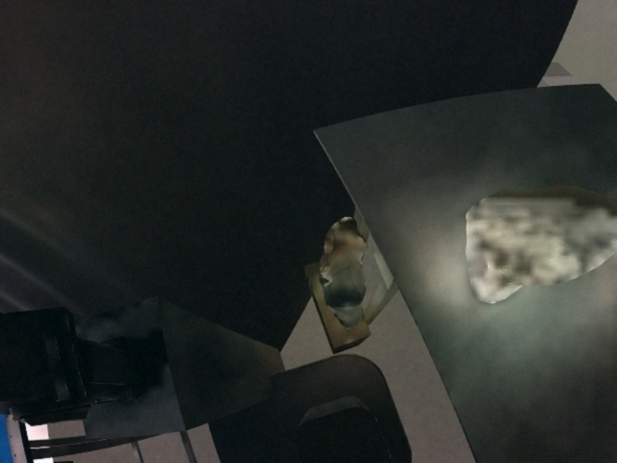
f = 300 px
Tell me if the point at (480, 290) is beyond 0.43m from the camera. no
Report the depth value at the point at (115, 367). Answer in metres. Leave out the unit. 0.209
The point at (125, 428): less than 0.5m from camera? yes
